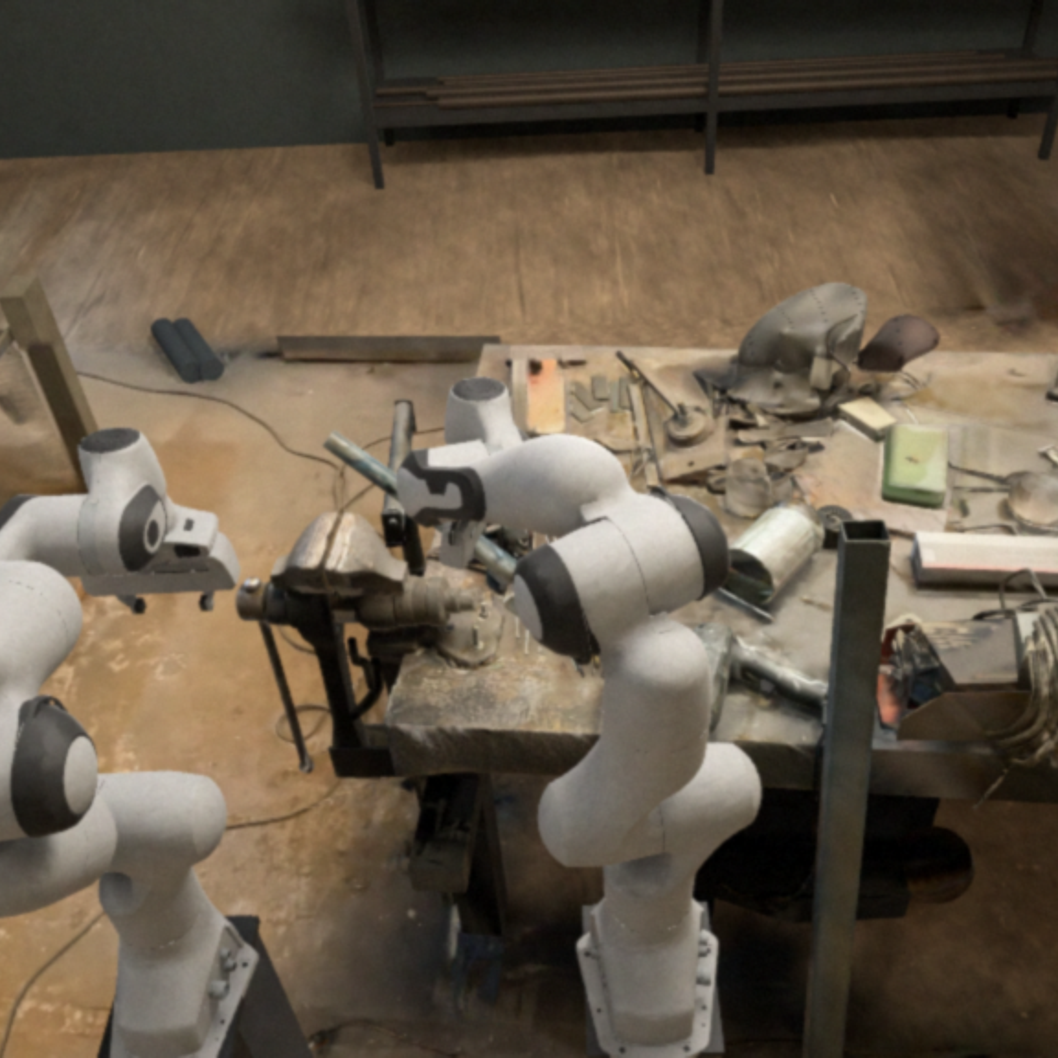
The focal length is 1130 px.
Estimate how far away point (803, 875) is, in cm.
188.8
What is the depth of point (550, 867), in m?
2.563
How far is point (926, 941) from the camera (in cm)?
239.7
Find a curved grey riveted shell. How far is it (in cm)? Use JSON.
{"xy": [836, 329], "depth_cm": 224.2}
